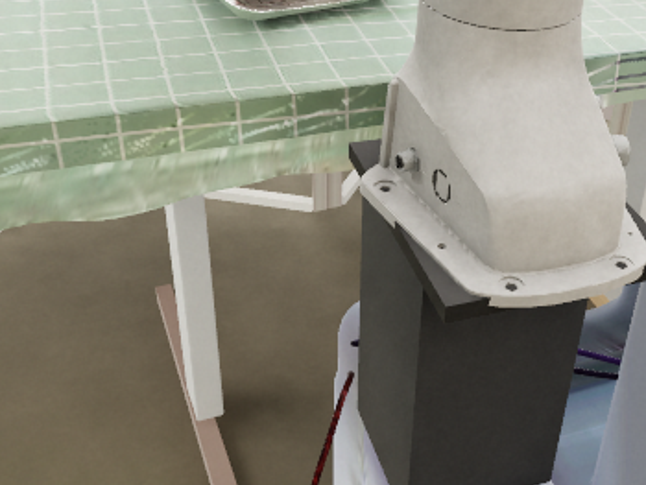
How far into the scene is the spot at pixel (501, 96), counting from the camera in meters? A rough figure will do. Tell me briefly. -> It's 0.56 meters away.
Can you tell me which is farther away, the spot at pixel (591, 78) or the spot at pixel (526, 32)? Tell me briefly. -> Looks like the spot at pixel (591, 78).
Camera distance of the spot at pixel (578, 194) in meters? A rough figure will do. Tell me briefly. -> Depth: 0.55 meters.
Roughly how far is the spot at pixel (458, 159) from the spot at pixel (493, 249) in the actual scene in meters? A rough figure will do. Tell me briefly. -> Around 0.06 meters, point to point.
Which is farther away in this picture, the spot at pixel (458, 159) or the spot at pixel (299, 94)? Tell me briefly. -> Looks like the spot at pixel (299, 94).
